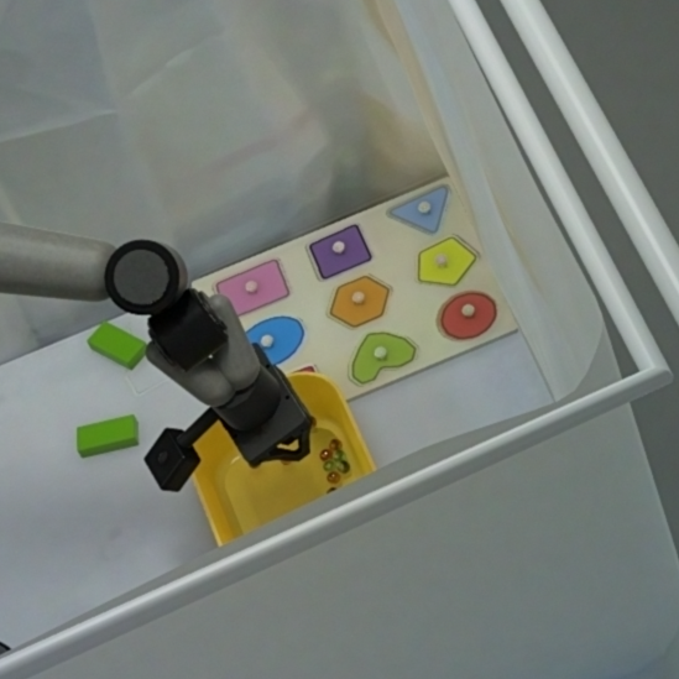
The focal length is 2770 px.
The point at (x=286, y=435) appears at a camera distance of 239 centimetres.
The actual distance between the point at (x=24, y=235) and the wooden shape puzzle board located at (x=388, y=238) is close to 49 centimetres.
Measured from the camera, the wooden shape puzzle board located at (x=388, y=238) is 270 centimetres away.
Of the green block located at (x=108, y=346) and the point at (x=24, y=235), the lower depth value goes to the point at (x=24, y=235).
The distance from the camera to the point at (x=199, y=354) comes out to 234 centimetres.
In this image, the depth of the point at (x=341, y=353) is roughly 263 centimetres.
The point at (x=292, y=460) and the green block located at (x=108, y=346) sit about 30 centimetres from each other.
